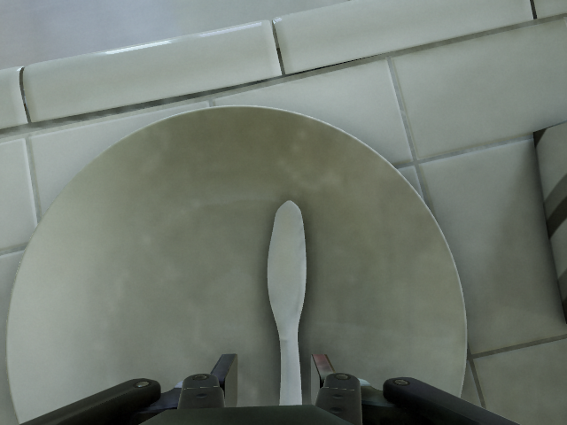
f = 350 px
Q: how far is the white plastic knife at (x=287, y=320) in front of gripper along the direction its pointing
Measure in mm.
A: 12
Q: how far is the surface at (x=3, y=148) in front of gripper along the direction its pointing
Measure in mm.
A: 31
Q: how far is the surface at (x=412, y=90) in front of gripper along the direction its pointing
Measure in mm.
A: 25
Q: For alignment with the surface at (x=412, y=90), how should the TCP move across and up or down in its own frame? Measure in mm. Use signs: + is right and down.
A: 79, -151
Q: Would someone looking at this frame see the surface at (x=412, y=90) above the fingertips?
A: yes
